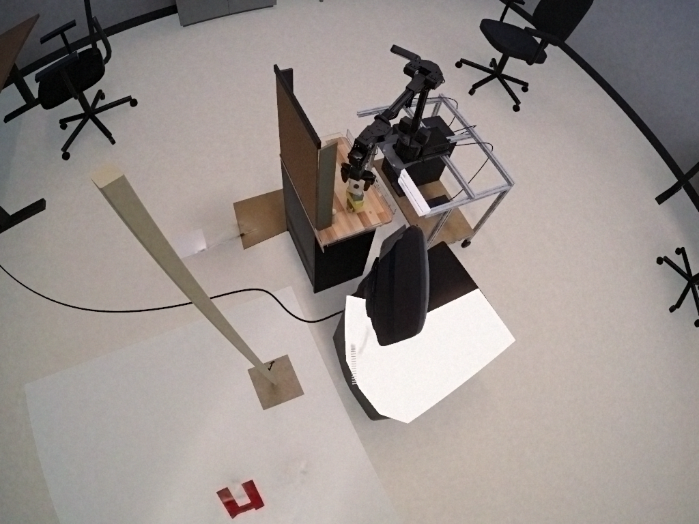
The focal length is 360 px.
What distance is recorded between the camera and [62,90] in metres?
1.39

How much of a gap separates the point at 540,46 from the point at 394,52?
1.54m

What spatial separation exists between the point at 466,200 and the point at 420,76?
0.51 meters

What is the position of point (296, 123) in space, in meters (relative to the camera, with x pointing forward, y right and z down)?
(0.865, -0.136, -0.355)

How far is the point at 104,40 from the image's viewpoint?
1465 mm

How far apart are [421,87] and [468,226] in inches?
34.44

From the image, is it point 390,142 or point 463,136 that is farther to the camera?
point 463,136

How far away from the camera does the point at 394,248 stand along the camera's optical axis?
963 millimetres

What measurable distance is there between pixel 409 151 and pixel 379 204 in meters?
0.22

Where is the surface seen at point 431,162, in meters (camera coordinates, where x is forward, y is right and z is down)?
(1.514, 0.361, -0.440)

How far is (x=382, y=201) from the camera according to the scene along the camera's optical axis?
1157mm

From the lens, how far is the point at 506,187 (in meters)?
1.26

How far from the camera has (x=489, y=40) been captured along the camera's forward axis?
6.548ft

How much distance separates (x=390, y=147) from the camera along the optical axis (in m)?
1.23

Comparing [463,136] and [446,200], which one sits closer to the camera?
[463,136]

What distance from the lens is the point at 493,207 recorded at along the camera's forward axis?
1.40 meters

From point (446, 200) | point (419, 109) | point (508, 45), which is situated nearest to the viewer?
point (419, 109)

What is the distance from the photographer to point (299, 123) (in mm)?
839

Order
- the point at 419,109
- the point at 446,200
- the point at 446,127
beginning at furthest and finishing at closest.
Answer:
the point at 446,200, the point at 446,127, the point at 419,109

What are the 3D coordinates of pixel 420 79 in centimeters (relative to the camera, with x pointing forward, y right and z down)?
(84.8, 18.7, -48.3)

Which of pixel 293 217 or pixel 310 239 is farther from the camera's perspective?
pixel 293 217

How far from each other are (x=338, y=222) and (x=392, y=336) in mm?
390

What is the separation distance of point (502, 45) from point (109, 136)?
259.3 centimetres
